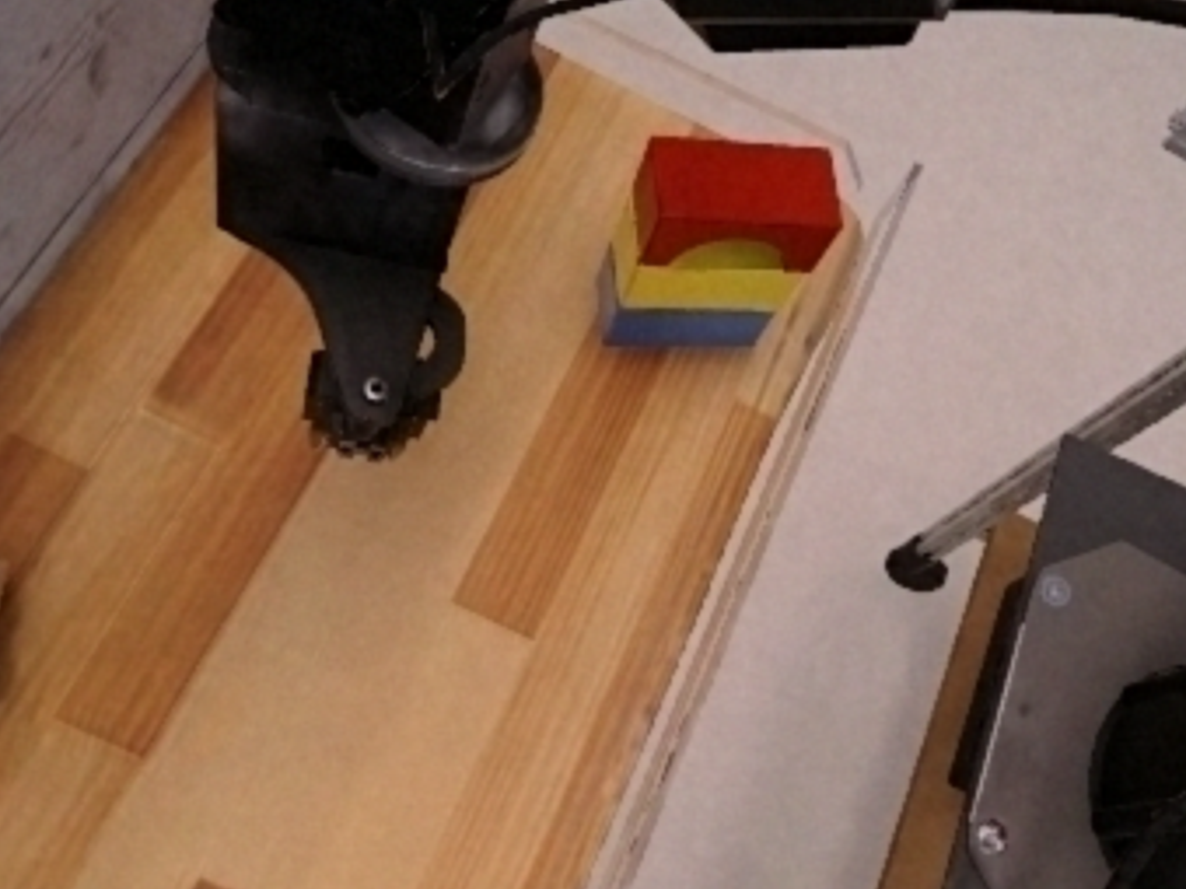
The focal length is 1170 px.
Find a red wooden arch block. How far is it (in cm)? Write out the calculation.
Location: (725, 194)
Edges: (634, 199), (839, 209)
Size in the image = √((839 − 634)² + (209 − 199)²) = 205 px
True size ≈ 6.5 cm
Distance from the camera = focal length × true size / size in the image = 1170 × 6.5 / 205 = 37.1 cm
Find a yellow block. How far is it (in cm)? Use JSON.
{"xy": [732, 264], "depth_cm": 38.8}
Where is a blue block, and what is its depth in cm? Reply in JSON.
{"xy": [729, 334], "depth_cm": 43.3}
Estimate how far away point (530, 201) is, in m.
0.45
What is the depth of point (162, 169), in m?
0.41
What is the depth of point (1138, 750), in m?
0.34
